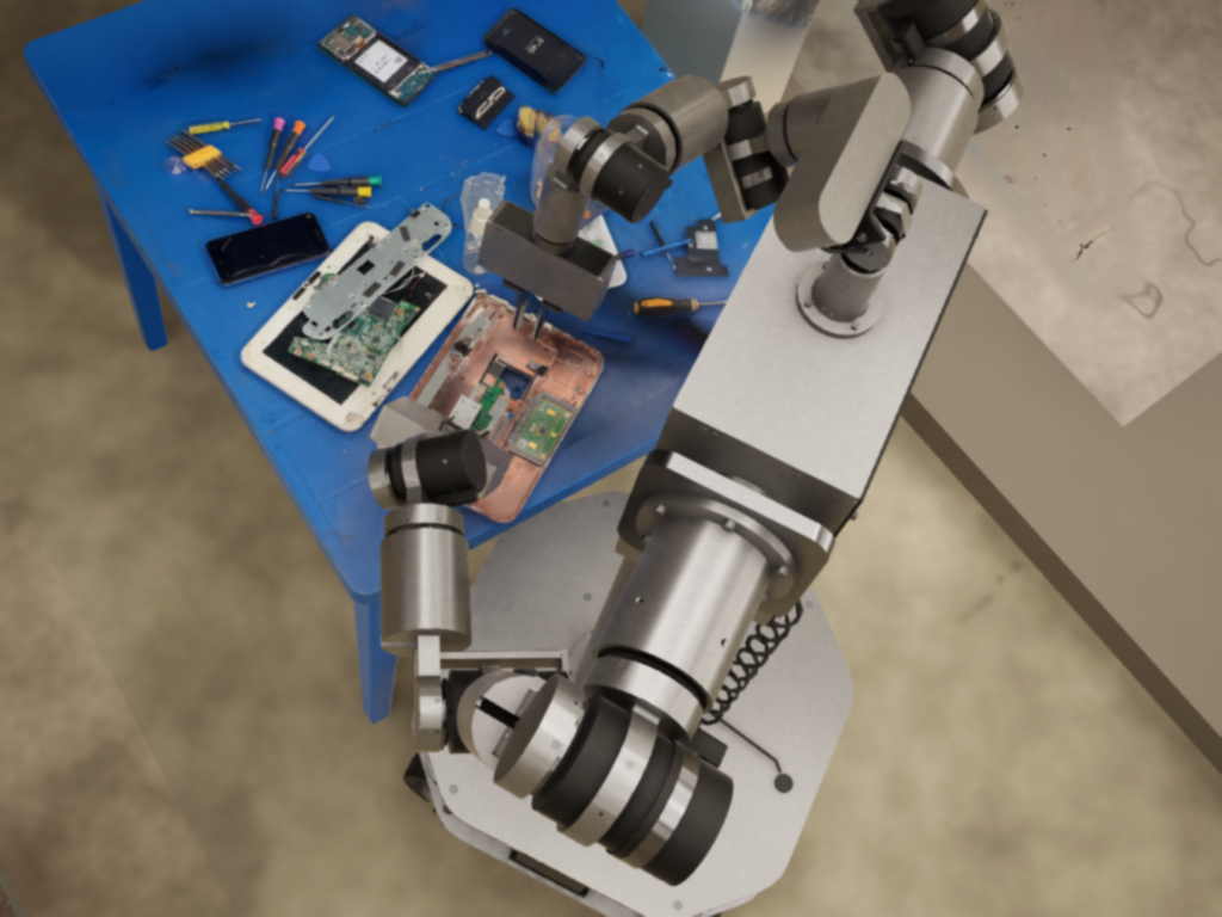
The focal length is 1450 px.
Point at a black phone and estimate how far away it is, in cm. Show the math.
Location: (252, 258)
Edge pixels: (211, 265), (323, 231)
Size in the image = √((323 - 211)² + (265 - 231)²) = 117 px
Real size ≈ 15.2 cm
Depth = focal length × real size / size in the image = 1450 × 15.2 / 117 = 188.4 cm
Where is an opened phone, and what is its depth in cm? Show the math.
Location: (397, 77)
Edge pixels: (332, 29), (422, 91)
Size in the image = √((422 - 332)² + (91 - 29)²) = 109 px
Real size ≈ 16.4 cm
Depth = focal length × real size / size in the image = 1450 × 16.4 / 109 = 218.2 cm
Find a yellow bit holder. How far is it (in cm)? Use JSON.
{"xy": [207, 157], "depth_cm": 195.1}
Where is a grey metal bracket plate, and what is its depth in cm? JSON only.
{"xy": [353, 289], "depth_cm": 188.7}
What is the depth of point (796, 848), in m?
2.461
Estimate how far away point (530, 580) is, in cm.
219.5
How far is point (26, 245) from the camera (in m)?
2.739
